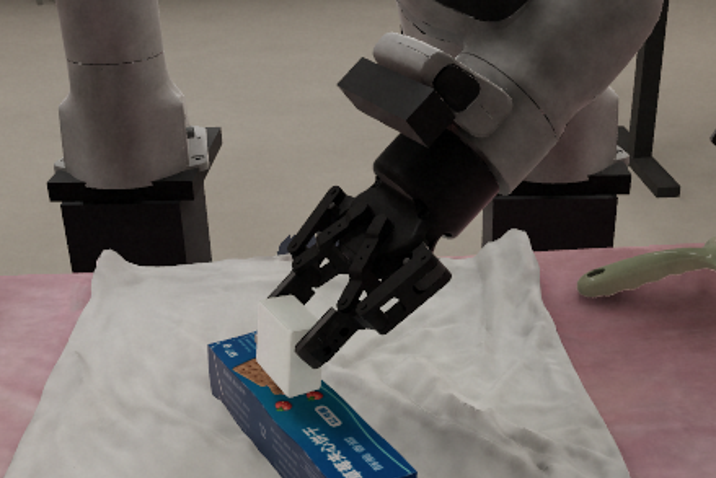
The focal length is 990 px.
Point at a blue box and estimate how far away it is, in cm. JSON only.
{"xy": [346, 457], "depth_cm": 60.9}
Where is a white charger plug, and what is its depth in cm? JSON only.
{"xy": [276, 322], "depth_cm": 63.9}
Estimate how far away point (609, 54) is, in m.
0.629
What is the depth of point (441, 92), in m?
0.593
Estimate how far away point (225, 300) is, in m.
0.905
